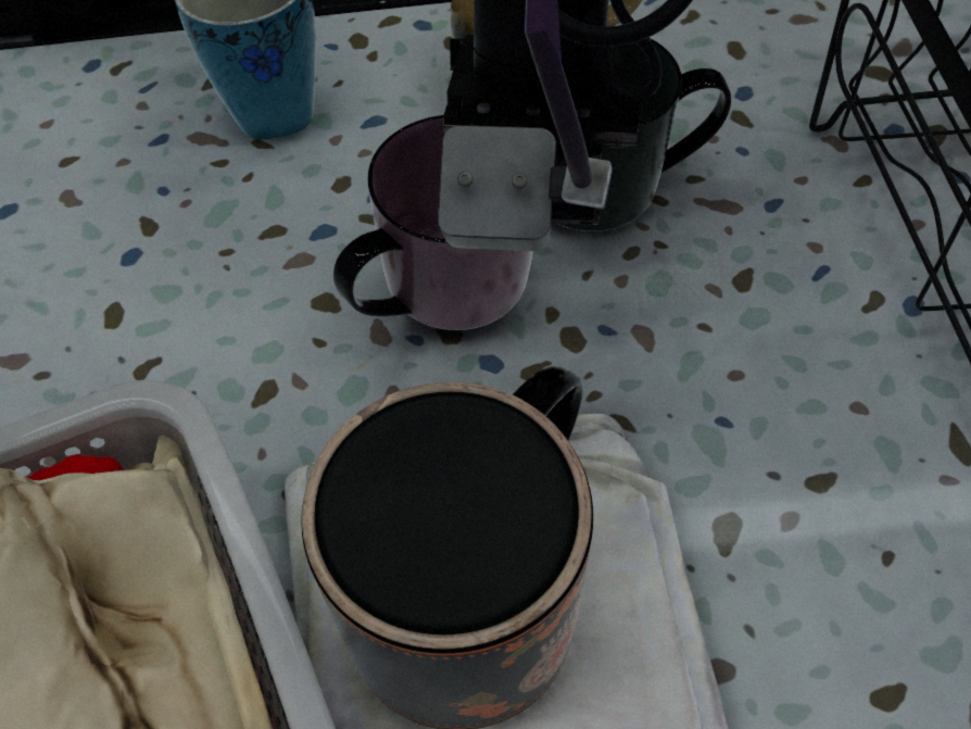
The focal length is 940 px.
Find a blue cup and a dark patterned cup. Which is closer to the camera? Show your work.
Blue cup: pixel (231, 16), depth: about 62.5 cm
Dark patterned cup: pixel (445, 551), depth: about 32.2 cm
Compare the depths: 32.2 < 62.5
Closer to the camera: dark patterned cup
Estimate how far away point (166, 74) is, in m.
0.687
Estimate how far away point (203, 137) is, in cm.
64.8
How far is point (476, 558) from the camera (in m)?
0.320
